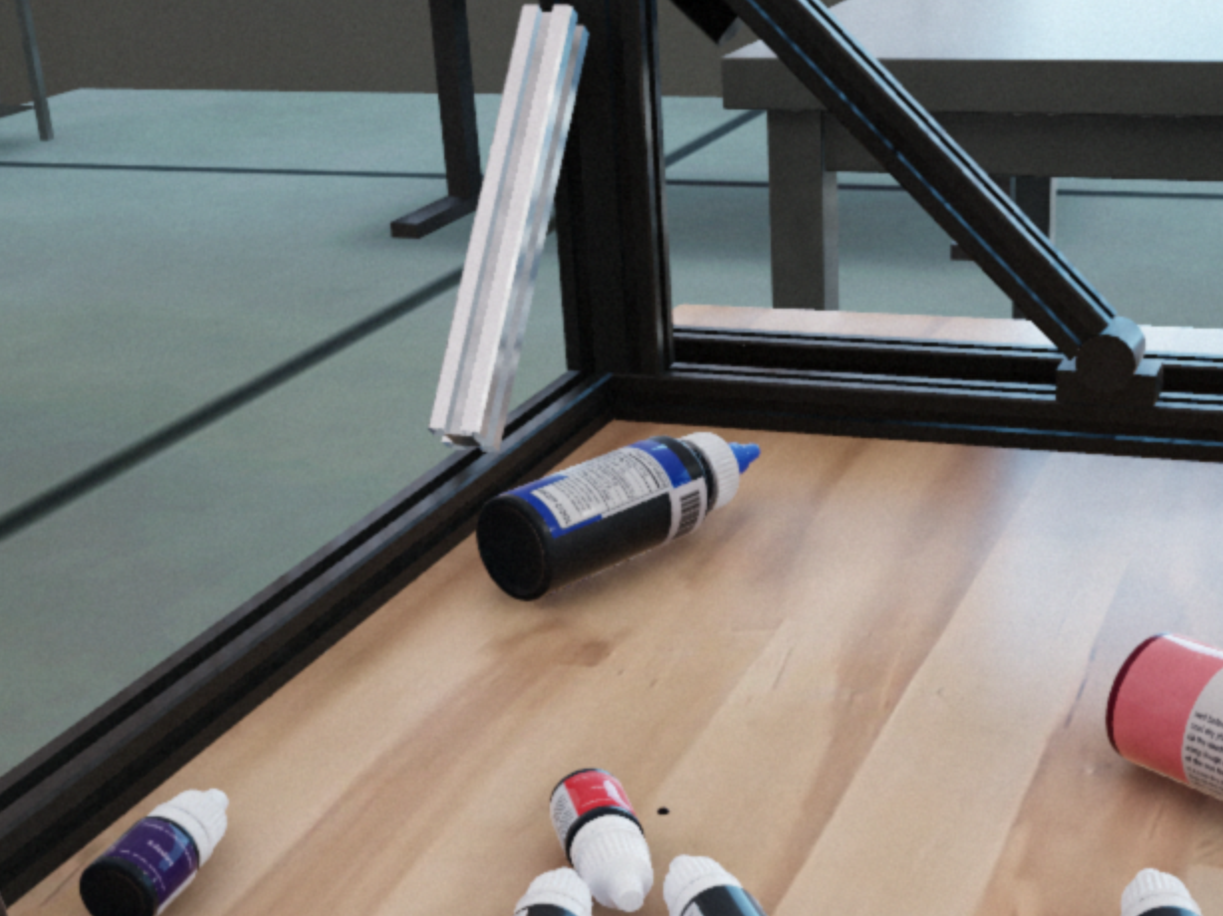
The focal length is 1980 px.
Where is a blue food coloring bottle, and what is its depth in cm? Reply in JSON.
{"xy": [552, 542], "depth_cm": 61.7}
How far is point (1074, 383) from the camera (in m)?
0.729
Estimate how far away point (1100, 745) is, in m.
0.529
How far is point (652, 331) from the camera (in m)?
0.777
